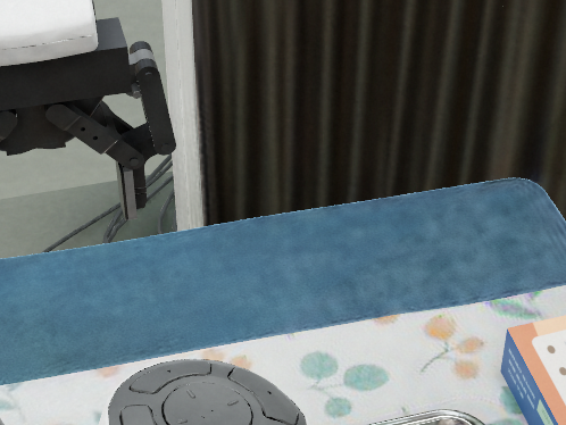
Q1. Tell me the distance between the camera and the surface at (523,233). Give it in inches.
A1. 48.6 in

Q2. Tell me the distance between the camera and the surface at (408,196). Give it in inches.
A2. 50.2 in

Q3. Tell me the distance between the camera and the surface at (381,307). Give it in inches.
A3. 45.7 in

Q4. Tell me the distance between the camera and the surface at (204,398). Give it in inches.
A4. 19.1 in

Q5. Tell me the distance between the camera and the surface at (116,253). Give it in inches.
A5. 47.8 in

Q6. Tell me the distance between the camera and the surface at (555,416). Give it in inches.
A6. 39.4 in

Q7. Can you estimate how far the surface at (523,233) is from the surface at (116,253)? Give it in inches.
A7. 14.4 in

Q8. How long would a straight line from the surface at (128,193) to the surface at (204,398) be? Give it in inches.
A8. 11.8 in

